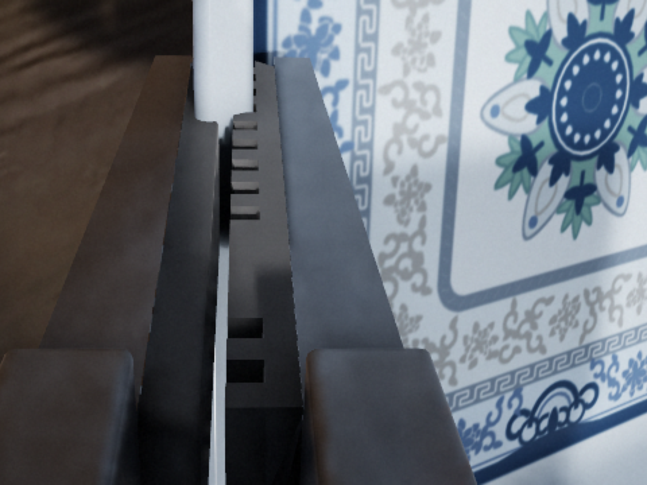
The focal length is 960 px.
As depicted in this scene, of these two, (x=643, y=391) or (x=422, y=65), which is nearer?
(x=422, y=65)

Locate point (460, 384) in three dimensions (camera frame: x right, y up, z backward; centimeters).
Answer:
(2.0, -2.1, -14.0)

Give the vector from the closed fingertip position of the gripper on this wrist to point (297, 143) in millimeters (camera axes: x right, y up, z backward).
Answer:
(7, -5, 21)

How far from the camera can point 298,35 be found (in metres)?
0.106

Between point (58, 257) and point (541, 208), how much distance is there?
12.4cm

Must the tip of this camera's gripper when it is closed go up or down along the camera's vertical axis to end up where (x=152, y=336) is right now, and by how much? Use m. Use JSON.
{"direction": "down", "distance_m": 0.018}

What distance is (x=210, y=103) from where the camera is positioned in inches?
3.14

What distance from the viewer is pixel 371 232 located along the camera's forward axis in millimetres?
121

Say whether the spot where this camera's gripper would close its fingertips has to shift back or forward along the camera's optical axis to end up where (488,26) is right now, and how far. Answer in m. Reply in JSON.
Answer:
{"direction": "forward", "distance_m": 0.027}

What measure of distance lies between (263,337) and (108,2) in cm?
17.2

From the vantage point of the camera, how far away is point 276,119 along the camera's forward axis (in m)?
0.081

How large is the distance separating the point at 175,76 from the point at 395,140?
3.8 cm

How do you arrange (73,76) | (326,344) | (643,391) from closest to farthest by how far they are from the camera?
(326,344), (643,391), (73,76)

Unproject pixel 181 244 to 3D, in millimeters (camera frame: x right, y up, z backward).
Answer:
(-9, 0, -62)

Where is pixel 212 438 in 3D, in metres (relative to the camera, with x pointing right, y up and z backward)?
(-0.010, -0.018, -0.090)

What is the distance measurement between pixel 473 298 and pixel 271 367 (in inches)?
3.54

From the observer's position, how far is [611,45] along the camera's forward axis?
13.9 centimetres

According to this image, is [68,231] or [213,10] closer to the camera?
[213,10]

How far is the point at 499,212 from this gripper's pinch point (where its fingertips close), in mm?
51

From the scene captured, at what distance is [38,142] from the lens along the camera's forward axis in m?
0.209

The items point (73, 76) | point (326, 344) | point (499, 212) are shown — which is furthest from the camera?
point (73, 76)

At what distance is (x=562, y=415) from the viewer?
0.158 metres

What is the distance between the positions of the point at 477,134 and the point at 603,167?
2.9 cm

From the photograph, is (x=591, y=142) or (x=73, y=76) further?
(x=73, y=76)

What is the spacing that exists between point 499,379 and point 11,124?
4.70 inches

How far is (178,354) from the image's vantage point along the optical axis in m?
0.051

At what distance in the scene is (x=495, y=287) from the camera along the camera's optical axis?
13.9 cm
